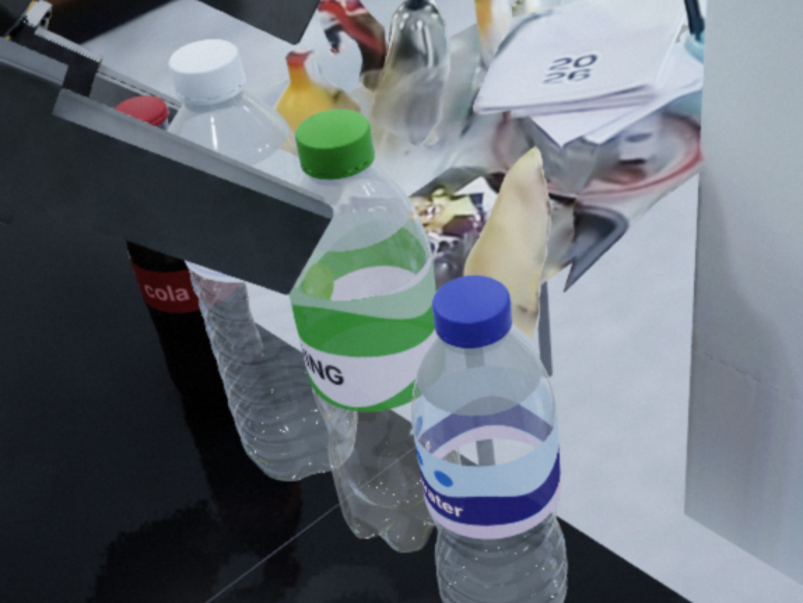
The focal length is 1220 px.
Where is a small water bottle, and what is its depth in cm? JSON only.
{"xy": [486, 393], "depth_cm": 47.7}
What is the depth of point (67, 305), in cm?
81.0
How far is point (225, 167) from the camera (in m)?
0.209
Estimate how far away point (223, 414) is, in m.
0.716
